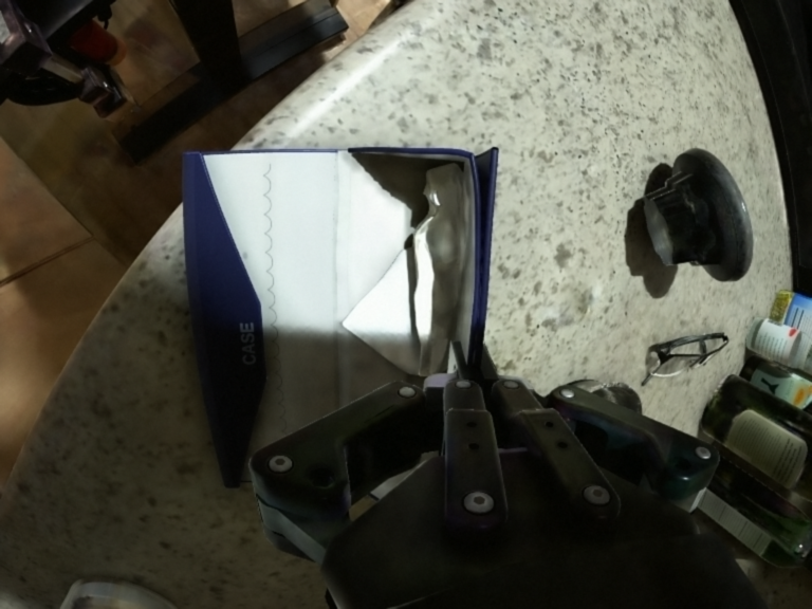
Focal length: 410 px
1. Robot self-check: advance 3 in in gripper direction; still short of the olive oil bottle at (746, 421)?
Yep.
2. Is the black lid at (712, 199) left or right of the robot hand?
Right.
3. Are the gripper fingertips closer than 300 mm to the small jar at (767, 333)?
Nope.
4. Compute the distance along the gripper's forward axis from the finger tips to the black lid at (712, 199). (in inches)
1.8 in.
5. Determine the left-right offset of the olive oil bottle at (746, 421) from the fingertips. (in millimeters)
352 mm right.
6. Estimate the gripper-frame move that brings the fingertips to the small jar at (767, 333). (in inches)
16.1 in right, 2.6 in down, 6.7 in forward.
